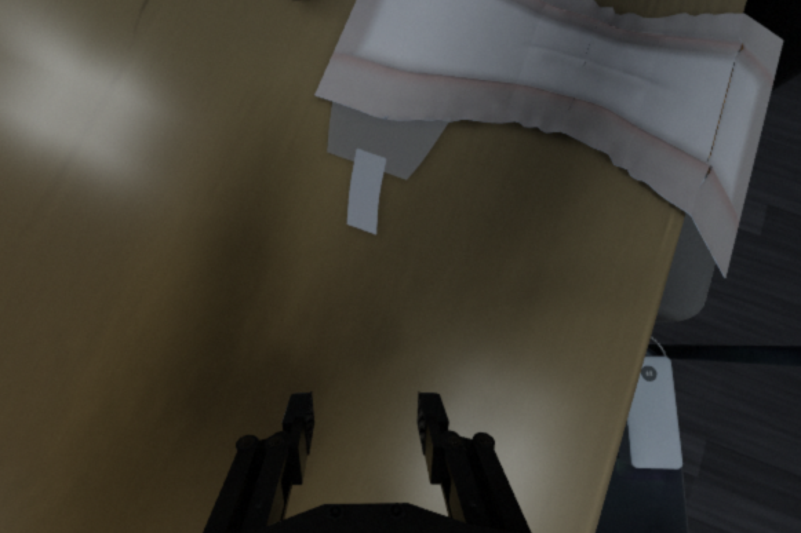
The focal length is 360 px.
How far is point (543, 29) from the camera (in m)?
0.256
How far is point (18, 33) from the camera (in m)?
0.272
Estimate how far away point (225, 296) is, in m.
0.238
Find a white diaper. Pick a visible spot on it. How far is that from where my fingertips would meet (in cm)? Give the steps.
Where the fingertips would meet: pixel (365, 406), depth ≈ 15.5 cm
White diaper: pixel (633, 69), depth ≈ 25.0 cm
Forward = object depth − fingertip depth = 25.0 − 15.5 = 9.5 cm
Right of the fingertips ≈ 18.6 cm
Down from the fingertips ≈ -20.0 cm
Total distance = √(forward² + right² + down²) = √(9.5² + 18.6² + (-20.0)²) = 28.9 cm
